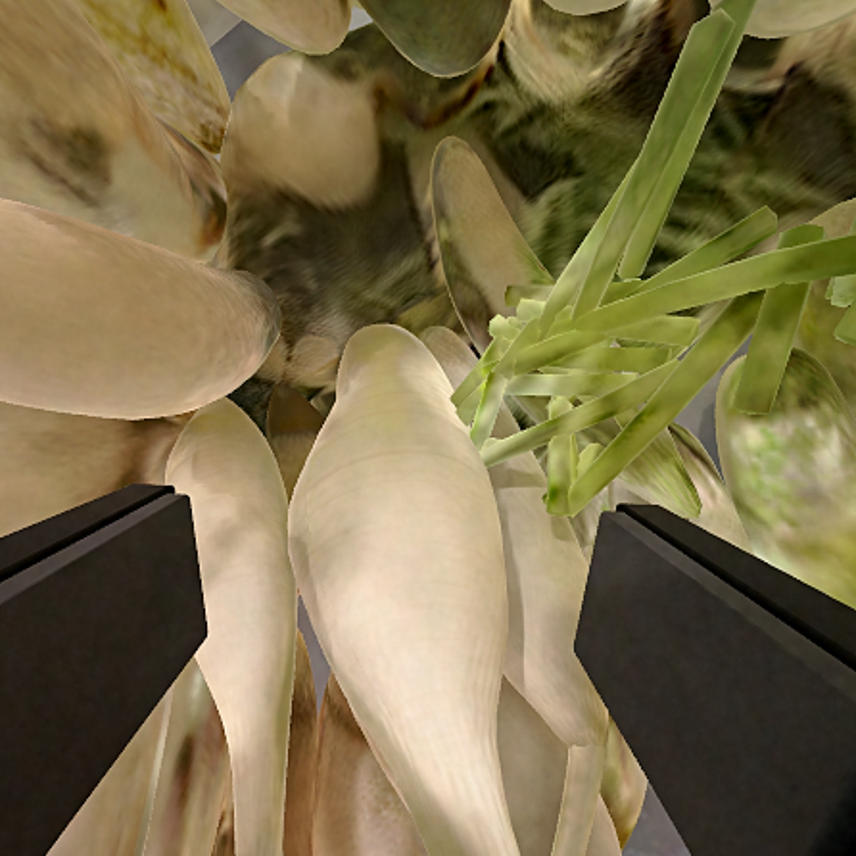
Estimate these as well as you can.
Move the end effector until it points at the surface at (102, 215) — how far in each direction, sideways and vertical? In centimeters, please. Answer: left 7.8 cm, up 7.1 cm
Which gripper-frame move puts the fingers right at the white radish at pixel (428, 546)? In centimeters, please. Answer: right 0.6 cm, up 0.0 cm, forward 1.0 cm
Would the hand remain short of the surface at (830, 361) following a 4.3 cm forward move along its axis? Answer: yes
Would the gripper have to move left or right to meet the surface at (830, 361)? Answer: right
Tell me the distance from the viewpoint to the surface at (102, 215). In centimeters, please. Answer: about 9.9 cm
